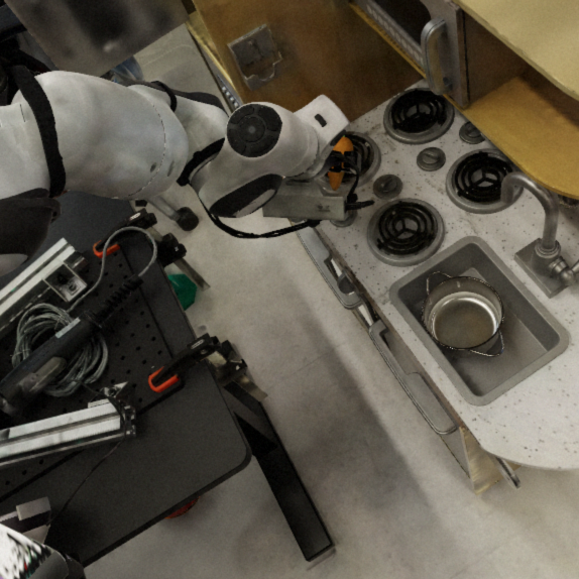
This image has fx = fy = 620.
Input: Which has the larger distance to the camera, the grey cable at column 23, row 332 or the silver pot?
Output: the silver pot
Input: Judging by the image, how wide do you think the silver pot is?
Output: about 13 centimeters
